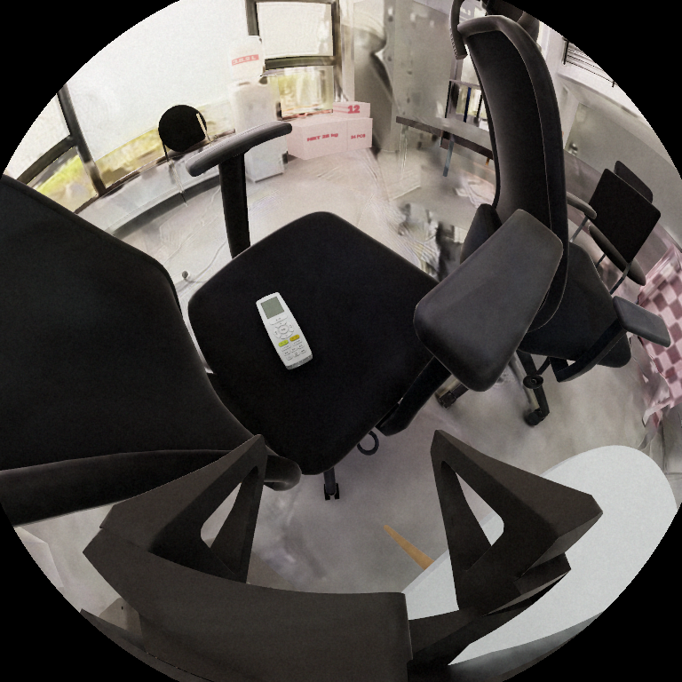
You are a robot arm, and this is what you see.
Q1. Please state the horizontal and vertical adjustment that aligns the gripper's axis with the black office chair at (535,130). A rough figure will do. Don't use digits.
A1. right: twenty-six centimetres, then up: twenty-eight centimetres

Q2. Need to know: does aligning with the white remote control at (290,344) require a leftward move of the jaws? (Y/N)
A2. Y

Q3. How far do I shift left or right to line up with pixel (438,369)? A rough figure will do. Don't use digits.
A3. right: eleven centimetres

